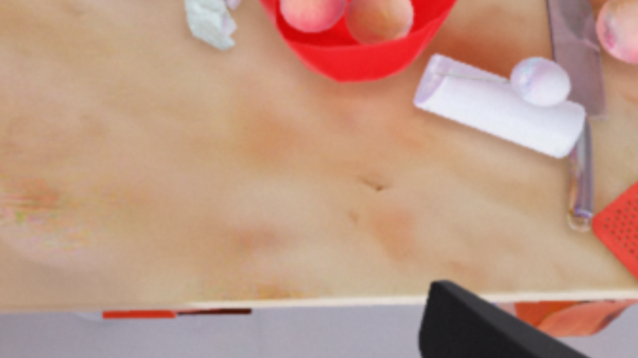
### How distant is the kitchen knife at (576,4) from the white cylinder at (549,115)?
I get 0.165 m.

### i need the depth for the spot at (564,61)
It's roughly 0.715 m from the lens.

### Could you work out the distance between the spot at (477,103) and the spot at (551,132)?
Close to 0.066 m.

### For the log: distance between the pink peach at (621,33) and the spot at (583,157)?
Best guess: 0.124 m.

